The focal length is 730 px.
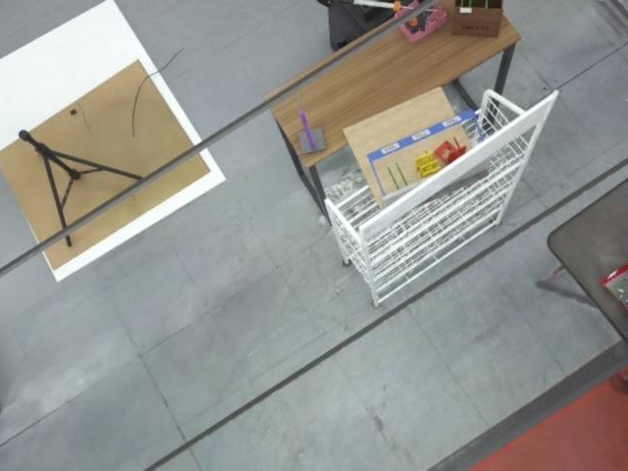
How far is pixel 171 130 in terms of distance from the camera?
12.611 ft

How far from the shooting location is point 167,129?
3850 millimetres

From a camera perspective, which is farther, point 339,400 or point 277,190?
point 277,190

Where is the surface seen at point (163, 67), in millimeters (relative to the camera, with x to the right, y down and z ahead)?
(-817, -912, 3970)

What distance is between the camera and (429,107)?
2.726 metres

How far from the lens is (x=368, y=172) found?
2.689 metres

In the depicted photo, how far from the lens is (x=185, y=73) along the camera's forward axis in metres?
3.944

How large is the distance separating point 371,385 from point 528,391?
2.315ft

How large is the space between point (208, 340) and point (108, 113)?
1353 mm

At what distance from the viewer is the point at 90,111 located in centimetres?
393.4

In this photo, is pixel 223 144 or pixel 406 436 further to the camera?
pixel 223 144

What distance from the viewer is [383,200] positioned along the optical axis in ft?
8.032

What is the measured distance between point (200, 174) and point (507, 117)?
1575mm

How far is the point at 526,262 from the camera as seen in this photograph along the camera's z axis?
3.455 m

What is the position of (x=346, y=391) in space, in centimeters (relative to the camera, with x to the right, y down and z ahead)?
(15.2, 72.2, 340.2)

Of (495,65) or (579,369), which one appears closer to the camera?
(579,369)

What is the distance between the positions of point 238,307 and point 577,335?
1585 millimetres
